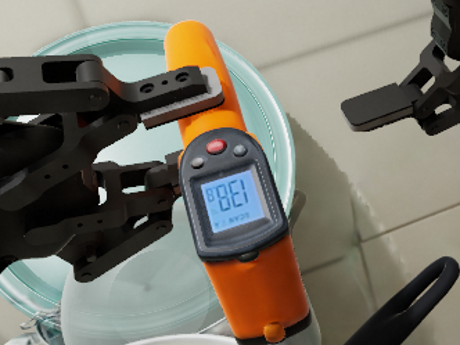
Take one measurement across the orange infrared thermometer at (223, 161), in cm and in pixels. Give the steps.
Actual span ≈ 16.4 cm
Endpoints: (188, 21), (269, 344)
Span in pixels = sqrt((269 - 188)^2 + (344 - 21)^2) = 333 px
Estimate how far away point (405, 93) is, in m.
0.394
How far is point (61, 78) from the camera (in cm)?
28.5
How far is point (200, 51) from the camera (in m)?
0.326
